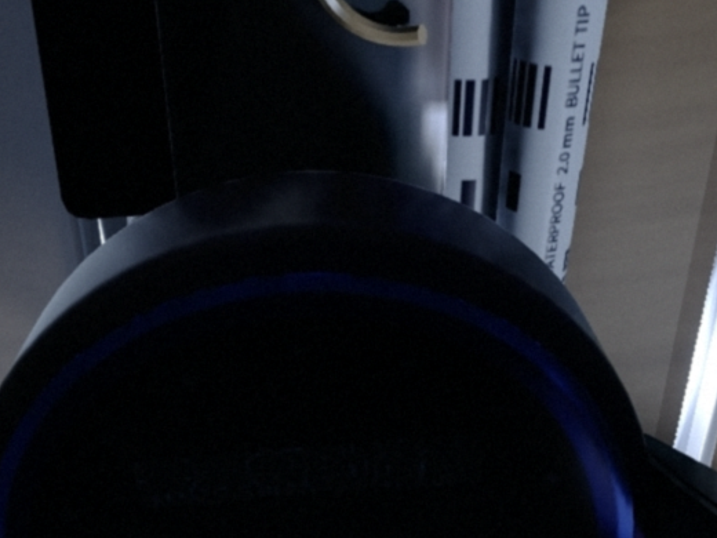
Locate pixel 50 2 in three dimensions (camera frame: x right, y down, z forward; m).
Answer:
(-0.050, -0.043, 0.113)

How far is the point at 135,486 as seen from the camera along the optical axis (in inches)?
2.93

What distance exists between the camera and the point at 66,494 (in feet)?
0.244

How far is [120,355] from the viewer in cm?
6.7

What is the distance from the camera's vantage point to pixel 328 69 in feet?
0.375

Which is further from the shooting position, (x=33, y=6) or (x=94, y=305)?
(x=33, y=6)

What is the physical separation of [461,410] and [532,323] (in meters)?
0.011

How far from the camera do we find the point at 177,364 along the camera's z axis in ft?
0.224

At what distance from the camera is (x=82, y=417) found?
70 millimetres

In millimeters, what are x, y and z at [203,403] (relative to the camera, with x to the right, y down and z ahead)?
(-15, 13, 70)

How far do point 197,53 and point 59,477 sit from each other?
0.224 feet

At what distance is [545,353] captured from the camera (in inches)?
2.75

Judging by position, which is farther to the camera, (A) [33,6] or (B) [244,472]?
(A) [33,6]

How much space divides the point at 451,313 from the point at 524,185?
2.98 inches

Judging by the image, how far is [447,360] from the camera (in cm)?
7.0

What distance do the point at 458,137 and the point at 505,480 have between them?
0.264ft

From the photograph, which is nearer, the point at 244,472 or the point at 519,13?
the point at 244,472

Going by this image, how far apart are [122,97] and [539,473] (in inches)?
3.53

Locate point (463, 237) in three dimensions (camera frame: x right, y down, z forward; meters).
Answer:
(0.011, -0.003, 0.071)

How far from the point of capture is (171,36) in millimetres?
111
